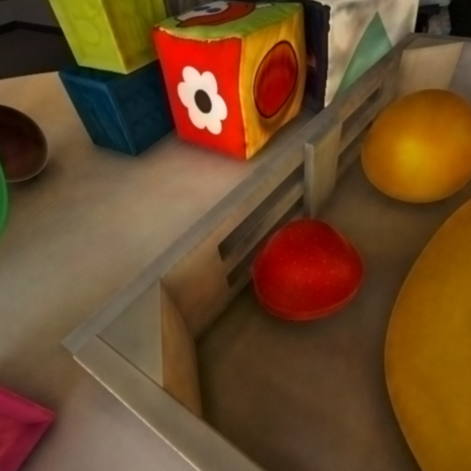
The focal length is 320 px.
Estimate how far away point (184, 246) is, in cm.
11.8
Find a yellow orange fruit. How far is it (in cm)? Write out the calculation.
Location: (417, 163)
Endpoints: (385, 108), (463, 186)
Apparent size = sqrt((463 - 385)^2 + (186 - 108)^2) = 110 px
True size: about 5.8 cm
Depth = focal length * true size / apparent size = 320 * 5.8 / 110 = 16.9 cm
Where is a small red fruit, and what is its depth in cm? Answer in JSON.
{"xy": [289, 277], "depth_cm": 12.0}
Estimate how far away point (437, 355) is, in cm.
10.0
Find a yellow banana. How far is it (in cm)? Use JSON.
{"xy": [466, 316], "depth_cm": 10.3}
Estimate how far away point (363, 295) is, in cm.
15.6
